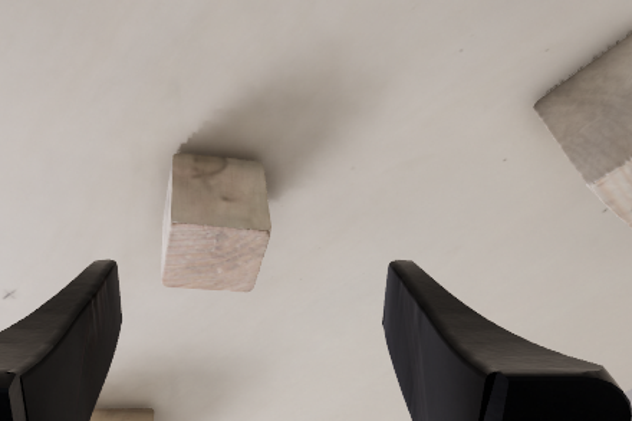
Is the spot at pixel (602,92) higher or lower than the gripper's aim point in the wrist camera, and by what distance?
Move 38 mm up.
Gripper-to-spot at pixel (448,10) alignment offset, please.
Jog 72 mm to the right and 67 mm up.
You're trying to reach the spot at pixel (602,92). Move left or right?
Going by the photo, right.
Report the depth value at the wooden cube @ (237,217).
I'd say 241 mm.
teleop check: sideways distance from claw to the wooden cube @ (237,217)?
5 mm to the left.
